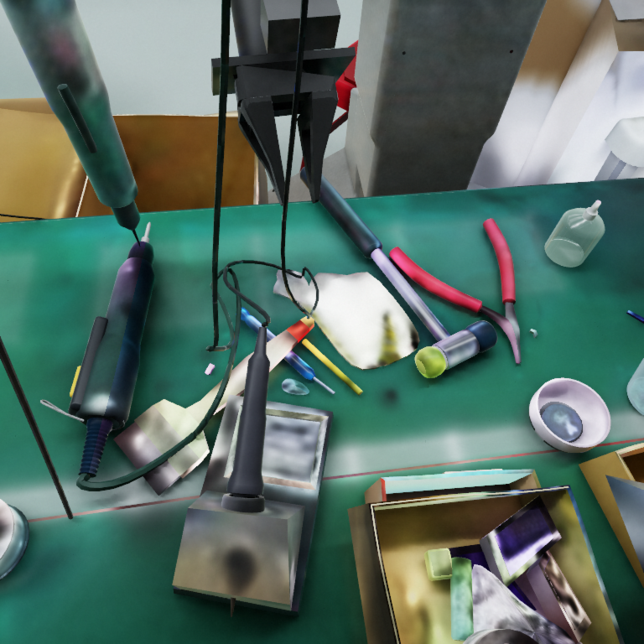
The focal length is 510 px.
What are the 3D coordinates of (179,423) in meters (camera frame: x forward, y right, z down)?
(0.438, -0.123, 0.088)

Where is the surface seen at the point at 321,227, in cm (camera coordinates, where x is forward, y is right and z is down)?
(58.6, 0.0, -10.8)

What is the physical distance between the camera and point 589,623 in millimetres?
336

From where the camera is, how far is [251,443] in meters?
0.370

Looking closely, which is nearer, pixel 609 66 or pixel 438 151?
pixel 438 151

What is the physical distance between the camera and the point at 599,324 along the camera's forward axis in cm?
53.1

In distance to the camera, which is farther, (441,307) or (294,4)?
(441,307)

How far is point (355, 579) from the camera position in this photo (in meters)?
0.389

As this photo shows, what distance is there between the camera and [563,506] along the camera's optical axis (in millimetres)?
368

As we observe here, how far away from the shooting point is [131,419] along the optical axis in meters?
0.449

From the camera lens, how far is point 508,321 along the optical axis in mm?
516

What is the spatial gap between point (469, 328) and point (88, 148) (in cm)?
36.3

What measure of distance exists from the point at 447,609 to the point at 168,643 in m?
0.197

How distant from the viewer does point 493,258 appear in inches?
22.58

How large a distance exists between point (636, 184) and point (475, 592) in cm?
56.5

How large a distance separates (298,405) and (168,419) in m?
0.113

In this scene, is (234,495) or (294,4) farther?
(234,495)

